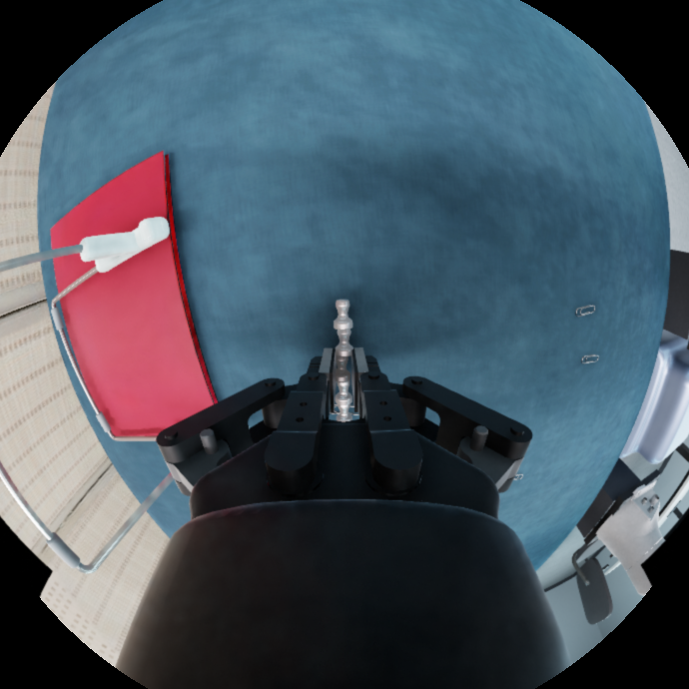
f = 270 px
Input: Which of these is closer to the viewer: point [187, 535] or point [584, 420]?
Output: point [187, 535]
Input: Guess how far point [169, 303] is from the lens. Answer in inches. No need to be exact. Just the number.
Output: 6
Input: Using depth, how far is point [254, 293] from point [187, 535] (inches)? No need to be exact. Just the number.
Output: 6
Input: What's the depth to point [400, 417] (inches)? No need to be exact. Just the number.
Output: 3
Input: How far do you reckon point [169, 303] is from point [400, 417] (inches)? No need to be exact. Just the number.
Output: 6
